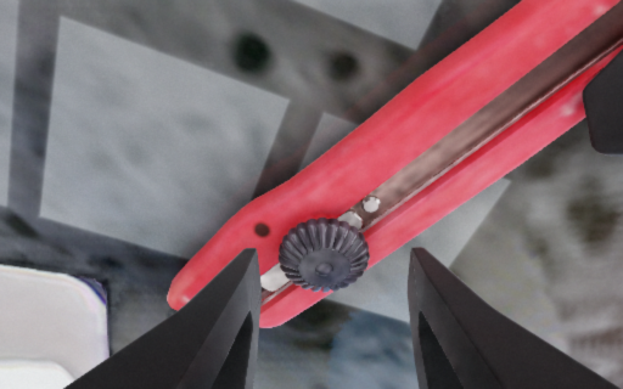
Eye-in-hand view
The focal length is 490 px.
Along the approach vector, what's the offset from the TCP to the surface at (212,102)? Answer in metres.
0.019
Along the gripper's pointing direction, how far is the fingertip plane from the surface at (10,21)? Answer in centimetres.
1.9
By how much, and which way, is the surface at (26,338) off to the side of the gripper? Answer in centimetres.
left: 9.8
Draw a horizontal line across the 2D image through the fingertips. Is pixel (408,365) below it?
yes
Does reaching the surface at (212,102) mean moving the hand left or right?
left
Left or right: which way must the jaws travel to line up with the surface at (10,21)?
left
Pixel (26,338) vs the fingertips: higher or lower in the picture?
lower
